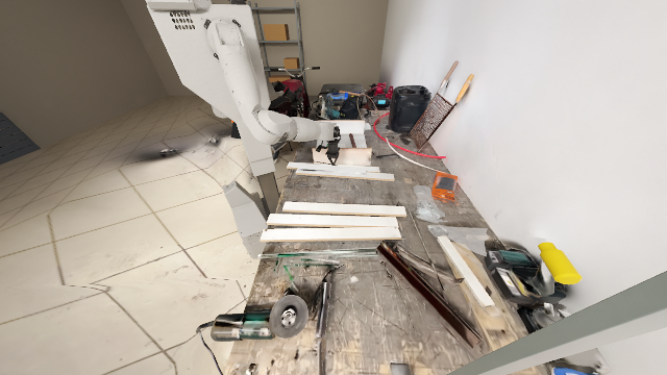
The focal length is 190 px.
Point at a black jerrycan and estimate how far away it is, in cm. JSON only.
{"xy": [402, 111], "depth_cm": 162.5}
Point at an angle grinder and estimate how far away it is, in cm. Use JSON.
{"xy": [266, 323], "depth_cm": 58.6}
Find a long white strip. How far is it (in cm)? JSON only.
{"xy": [321, 209], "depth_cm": 102.4}
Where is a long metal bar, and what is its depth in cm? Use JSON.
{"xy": [421, 265], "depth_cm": 77.0}
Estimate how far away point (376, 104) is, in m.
2.654
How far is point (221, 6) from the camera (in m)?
0.823
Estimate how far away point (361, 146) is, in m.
1.563
